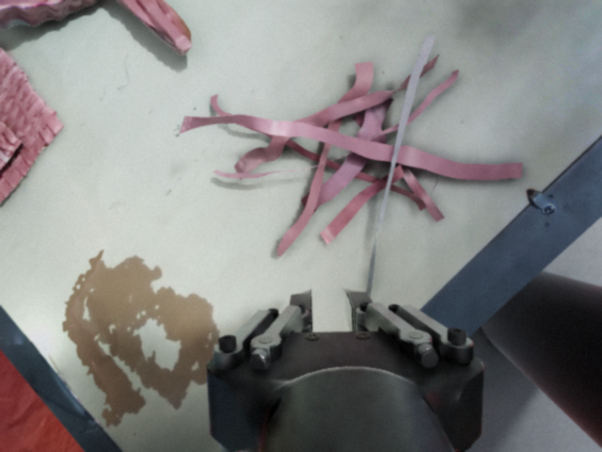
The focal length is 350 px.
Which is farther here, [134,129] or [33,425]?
[33,425]

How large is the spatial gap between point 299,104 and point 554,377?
32.3 centimetres

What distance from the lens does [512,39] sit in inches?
10.37

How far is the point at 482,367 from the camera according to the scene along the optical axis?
112 mm

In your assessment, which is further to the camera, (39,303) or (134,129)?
(39,303)

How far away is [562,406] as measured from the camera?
0.308 meters

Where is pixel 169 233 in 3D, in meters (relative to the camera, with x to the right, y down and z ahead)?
(-0.120, 0.006, 0.318)

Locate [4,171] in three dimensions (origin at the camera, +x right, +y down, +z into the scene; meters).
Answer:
(-0.294, -0.054, 0.345)

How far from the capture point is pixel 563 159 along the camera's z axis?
0.257m

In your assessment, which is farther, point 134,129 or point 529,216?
point 134,129

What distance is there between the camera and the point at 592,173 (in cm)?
25.4

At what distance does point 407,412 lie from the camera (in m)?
0.076

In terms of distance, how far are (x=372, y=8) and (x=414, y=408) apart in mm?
299

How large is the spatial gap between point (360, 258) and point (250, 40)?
8.24 inches

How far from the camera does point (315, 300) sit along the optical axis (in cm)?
29.3

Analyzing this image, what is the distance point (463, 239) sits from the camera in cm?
27.1

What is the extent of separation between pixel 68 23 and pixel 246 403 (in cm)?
39.9
